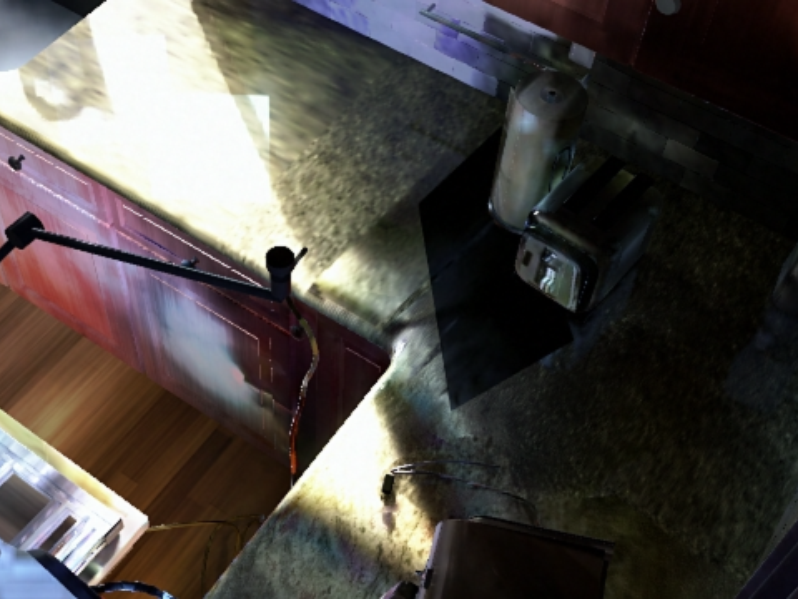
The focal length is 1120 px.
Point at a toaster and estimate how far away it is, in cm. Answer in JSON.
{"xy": [566, 225], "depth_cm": 181.4}
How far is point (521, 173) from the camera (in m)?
1.92
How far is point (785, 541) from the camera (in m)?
0.82
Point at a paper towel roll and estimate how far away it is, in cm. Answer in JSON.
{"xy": [522, 158], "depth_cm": 188.8}
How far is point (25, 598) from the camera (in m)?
1.06
